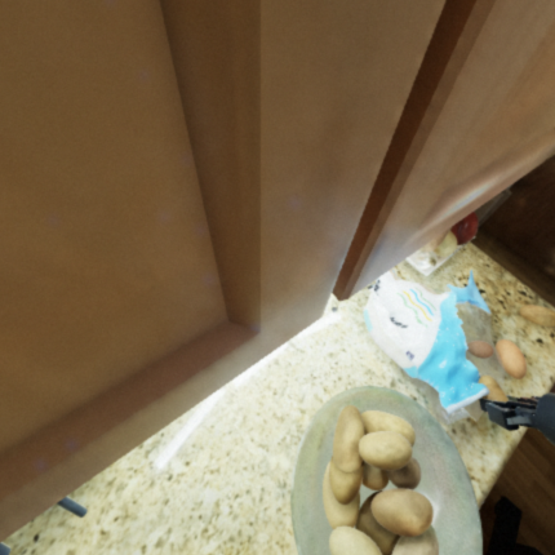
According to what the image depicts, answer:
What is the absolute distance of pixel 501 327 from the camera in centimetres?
73.0

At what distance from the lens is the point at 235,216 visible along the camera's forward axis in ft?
0.23

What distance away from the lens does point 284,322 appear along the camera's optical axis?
0.483ft

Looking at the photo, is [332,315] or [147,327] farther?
[332,315]

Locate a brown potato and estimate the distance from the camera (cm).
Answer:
(396, 509), 48.2 cm

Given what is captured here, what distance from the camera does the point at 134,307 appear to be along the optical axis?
8.5 centimetres

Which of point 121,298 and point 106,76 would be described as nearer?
point 106,76

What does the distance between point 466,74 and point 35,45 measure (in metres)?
0.10

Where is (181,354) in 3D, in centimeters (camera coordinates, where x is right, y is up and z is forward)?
(-3.6, -2.7, 12.3)

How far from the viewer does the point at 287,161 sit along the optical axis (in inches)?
2.34

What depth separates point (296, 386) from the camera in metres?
0.66

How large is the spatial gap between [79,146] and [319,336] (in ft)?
2.29

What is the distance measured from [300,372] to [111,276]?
639 mm

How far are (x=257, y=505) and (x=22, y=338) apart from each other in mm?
614

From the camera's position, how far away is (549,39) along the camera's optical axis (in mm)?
95

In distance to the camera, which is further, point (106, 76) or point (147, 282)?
point (147, 282)

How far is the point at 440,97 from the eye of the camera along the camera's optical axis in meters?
0.08

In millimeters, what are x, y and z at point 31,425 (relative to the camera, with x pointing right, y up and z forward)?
(-72, -41, 103)
